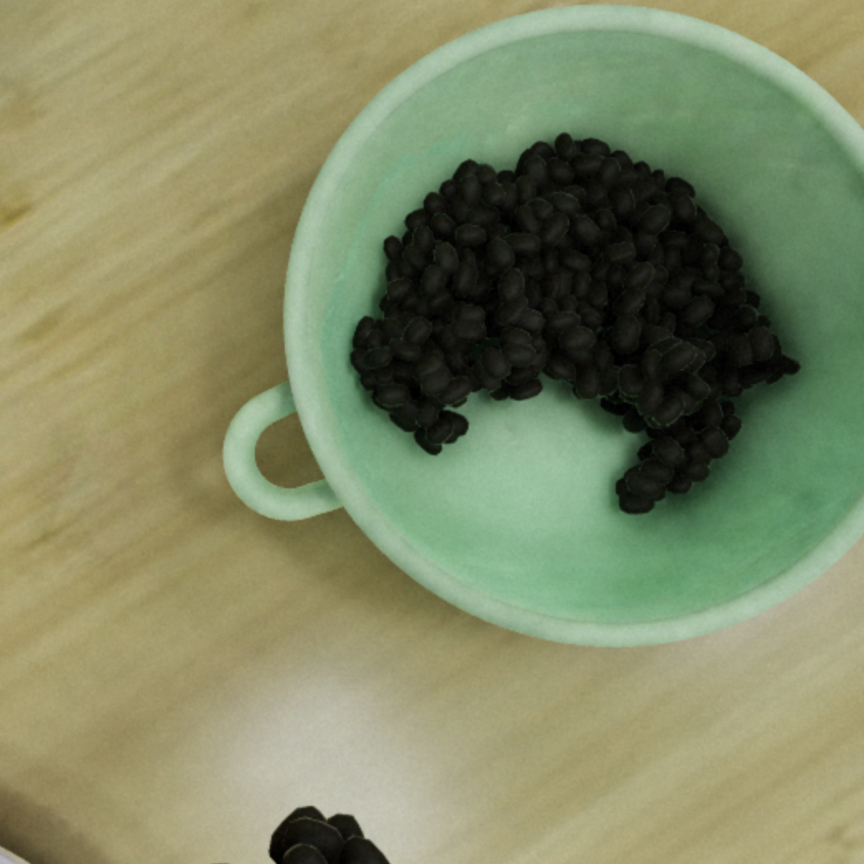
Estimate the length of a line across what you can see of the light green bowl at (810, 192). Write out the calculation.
Actual size ≈ 15.6 cm
Edge pixels: (506, 628), (713, 23)
Size in the image = sqrt((713 - 506)^2 + (628 - 23)^2) = 639 px
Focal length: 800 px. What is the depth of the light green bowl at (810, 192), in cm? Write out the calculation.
Depth = focal length * actual size / size in the image = 800 * 15.6 / 639 = 19.5 cm
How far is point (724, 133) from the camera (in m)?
0.218
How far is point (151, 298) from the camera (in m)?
0.248
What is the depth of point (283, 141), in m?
0.251
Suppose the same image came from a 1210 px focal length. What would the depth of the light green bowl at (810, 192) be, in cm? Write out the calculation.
Depth = focal length * actual size / size in the image = 1210 * 15.6 / 639 = 29.5 cm
